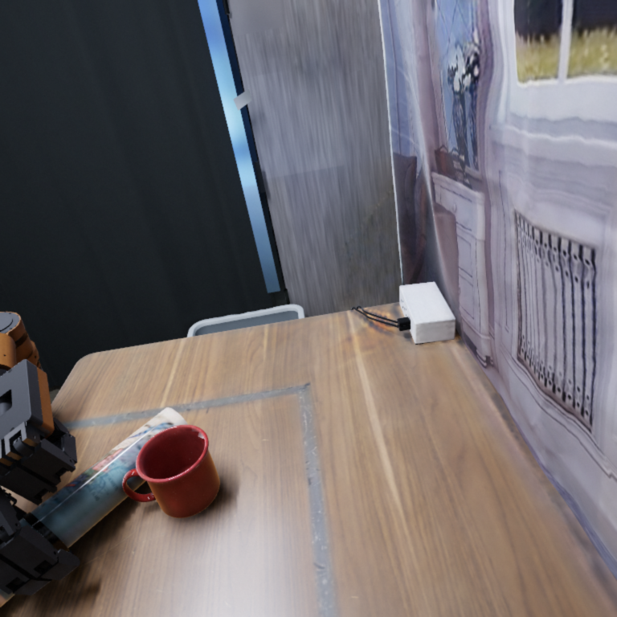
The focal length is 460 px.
distance camera to the point at [420, 390]:
71.4cm
distance camera to the white power outlet box at [431, 304]:
83.2cm
camera-to-point at [291, 116] distance:
182.4cm
depth of the point at [98, 316]:
216.9cm
the red cup at [186, 475] distance from lens:
55.2cm
distance the white power outlet box at [431, 304] to the red cup at [186, 475]:
50.3cm
the point at [466, 421]–the point at [560, 339] distance:
23.6cm
